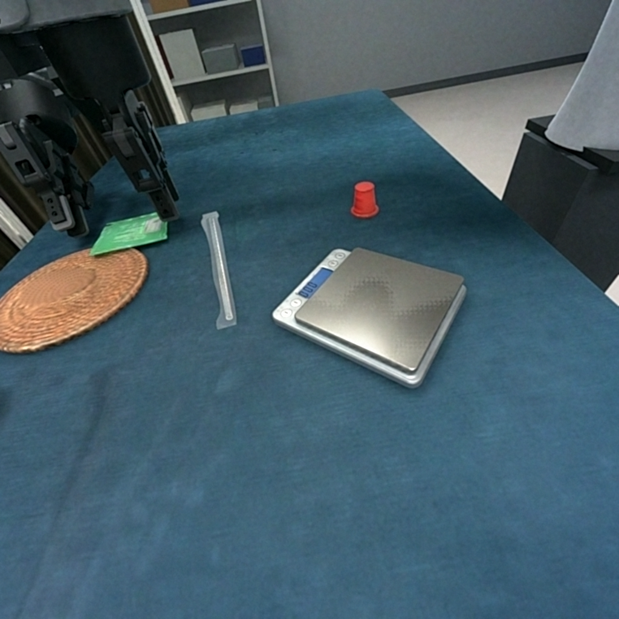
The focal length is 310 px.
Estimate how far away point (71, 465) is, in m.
0.194
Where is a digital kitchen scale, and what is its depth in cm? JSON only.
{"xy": [367, 326], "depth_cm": 21.6}
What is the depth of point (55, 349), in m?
0.269
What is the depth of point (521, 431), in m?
0.173
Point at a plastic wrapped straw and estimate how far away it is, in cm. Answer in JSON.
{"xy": [223, 293], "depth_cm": 28.1}
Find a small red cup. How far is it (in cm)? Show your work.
Location: (364, 196)
Opposite edges: (359, 183), (366, 217)
Apparent size = √((366 − 359)² + (217 − 183)²) = 35 px
Real size ≈ 3.8 cm
Depth = focal length × real size ÷ apparent size = 310 × 3.8 ÷ 35 = 33.7 cm
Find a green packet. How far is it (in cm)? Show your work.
Location: (116, 237)
Opposite edges: (98, 240), (166, 224)
Apparent size = √((166 − 98)² + (240 − 224)²) = 70 px
Real size ≈ 8.4 cm
Depth = focal length × real size ÷ apparent size = 310 × 8.4 ÷ 70 = 37.2 cm
